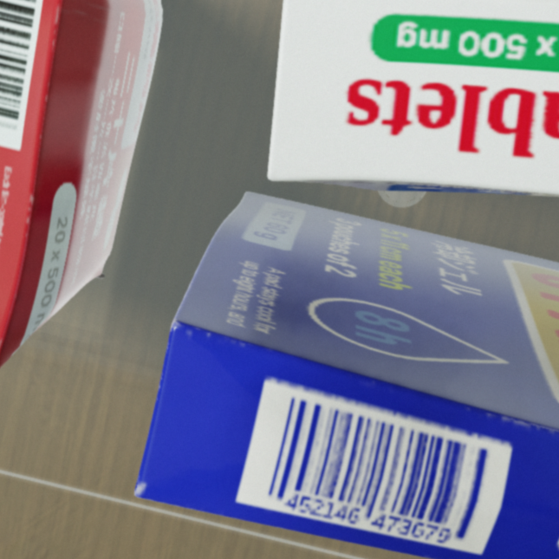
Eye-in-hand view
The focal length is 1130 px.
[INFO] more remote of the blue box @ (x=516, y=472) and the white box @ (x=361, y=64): The blue box.
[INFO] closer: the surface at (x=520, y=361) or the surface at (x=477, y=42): The surface at (x=477, y=42).
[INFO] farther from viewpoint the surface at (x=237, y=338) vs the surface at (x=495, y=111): The surface at (x=237, y=338).
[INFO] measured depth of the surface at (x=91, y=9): 169 millimetres.
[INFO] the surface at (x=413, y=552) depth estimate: 156 millimetres.
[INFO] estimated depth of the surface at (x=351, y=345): 165 millimetres.
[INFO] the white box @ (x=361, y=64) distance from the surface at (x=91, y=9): 59 millimetres.
